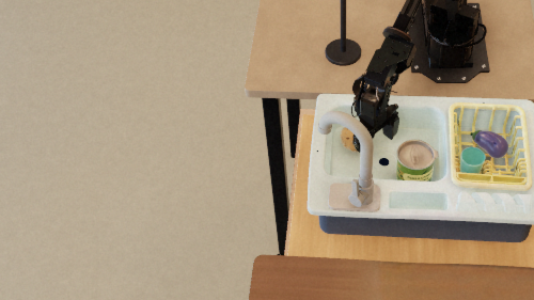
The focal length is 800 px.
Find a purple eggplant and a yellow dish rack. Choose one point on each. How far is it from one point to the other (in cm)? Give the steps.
Purple eggplant: pixel (488, 144), depth: about 138.7 cm
Yellow dish rack: pixel (515, 185), depth: about 130.3 cm
Offset across the image: about 6.8 cm
Depth offset = 138.7 - 130.3 = 8.4 cm
Distance = sqrt(offset across the image^2 + depth offset^2) = sqrt(6.8^2 + 8.4^2) = 10.8 cm
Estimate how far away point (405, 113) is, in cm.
144.8
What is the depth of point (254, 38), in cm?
171.8
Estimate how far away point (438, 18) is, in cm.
157.4
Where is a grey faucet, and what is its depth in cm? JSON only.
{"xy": [365, 180], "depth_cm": 124.6}
